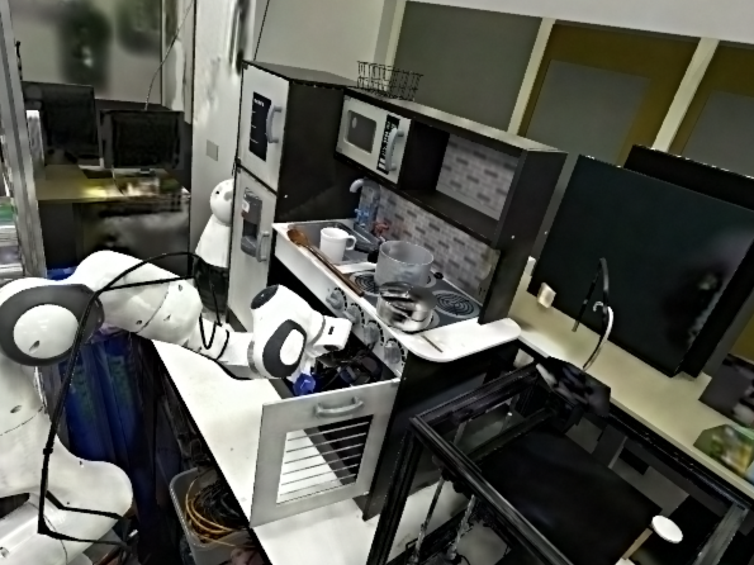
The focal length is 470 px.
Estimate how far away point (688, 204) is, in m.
0.999
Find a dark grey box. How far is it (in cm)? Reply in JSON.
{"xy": [740, 395], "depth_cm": 94.7}
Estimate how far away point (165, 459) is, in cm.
178.2
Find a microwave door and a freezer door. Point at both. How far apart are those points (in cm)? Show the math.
Microwave door: pixel (359, 133), depth ≈ 121.9 cm
Freezer door: pixel (261, 90), depth ≈ 127.3 cm
Difference across the image ≈ 29.5 cm
Depth difference = 127.3 - 121.9 = 5.4 cm
Distance = sqrt(difference across the image^2 + depth difference^2) = sqrt(29.5^2 + 5.4^2) = 30.0 cm
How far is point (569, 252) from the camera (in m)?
1.219
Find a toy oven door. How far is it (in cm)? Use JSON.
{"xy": [323, 457], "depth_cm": 98.0}
